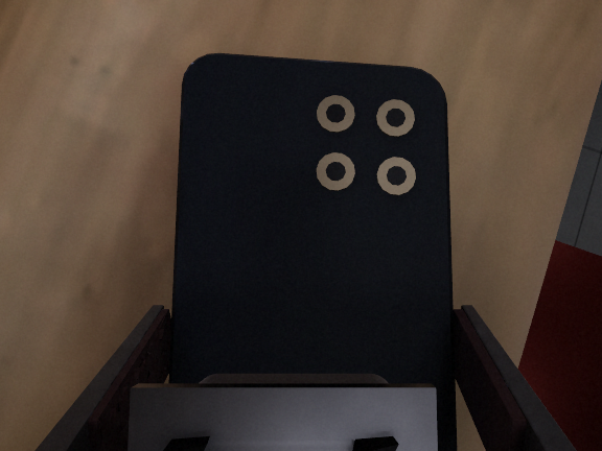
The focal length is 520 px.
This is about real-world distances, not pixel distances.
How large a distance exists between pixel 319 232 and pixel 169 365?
6.1cm

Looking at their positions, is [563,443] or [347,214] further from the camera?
[347,214]

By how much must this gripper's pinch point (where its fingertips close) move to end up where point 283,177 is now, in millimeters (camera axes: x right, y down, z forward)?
(-9, -50, 0)

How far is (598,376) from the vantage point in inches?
27.89

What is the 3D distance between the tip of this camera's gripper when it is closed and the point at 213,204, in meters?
0.05

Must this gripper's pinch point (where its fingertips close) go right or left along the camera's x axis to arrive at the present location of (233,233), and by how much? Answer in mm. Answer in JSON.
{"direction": "left", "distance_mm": 25}

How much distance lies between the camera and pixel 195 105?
168mm

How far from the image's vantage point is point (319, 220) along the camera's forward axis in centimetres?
16.2

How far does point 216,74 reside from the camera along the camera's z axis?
170mm

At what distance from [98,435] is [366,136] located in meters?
0.11

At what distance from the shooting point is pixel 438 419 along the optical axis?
153 millimetres

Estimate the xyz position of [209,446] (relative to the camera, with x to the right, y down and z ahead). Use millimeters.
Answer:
(-8, 19, 45)

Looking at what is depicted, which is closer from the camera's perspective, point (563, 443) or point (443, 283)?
point (563, 443)

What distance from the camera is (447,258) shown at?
159 mm

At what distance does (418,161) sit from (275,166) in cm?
4.6

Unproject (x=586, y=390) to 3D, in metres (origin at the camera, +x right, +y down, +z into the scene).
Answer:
(0.401, 0.233, 0.706)

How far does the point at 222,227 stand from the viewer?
0.16 metres

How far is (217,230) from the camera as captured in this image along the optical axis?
0.534 ft

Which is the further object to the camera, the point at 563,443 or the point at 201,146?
the point at 201,146

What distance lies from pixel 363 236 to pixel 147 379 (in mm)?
74

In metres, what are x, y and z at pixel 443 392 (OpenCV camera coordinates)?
(0.043, 0.050, 0.154)

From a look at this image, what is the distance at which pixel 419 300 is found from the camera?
6.20 inches

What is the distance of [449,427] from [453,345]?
24 millimetres

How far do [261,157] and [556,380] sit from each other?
2.302 ft
